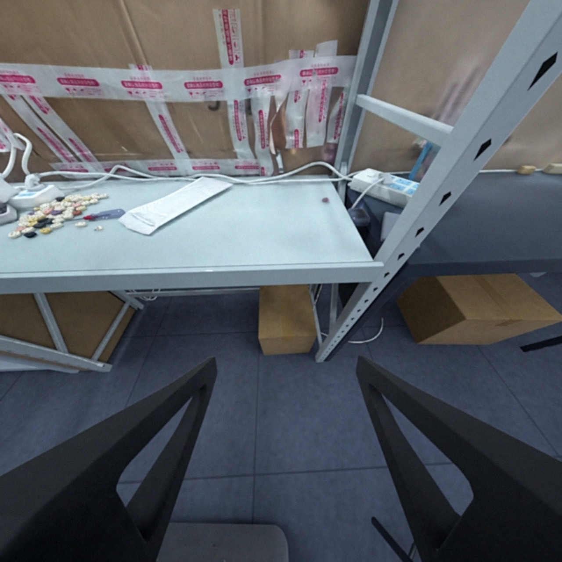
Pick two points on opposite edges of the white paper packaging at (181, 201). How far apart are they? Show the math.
Physical size ~ 27.6 cm
Opposite edges: (127, 227), (225, 182)
Apparent size = sqrt((225 - 127)**2 + (227 - 182)**2) = 108 px
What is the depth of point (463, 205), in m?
0.429
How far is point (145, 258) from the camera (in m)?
0.318
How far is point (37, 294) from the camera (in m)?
0.648
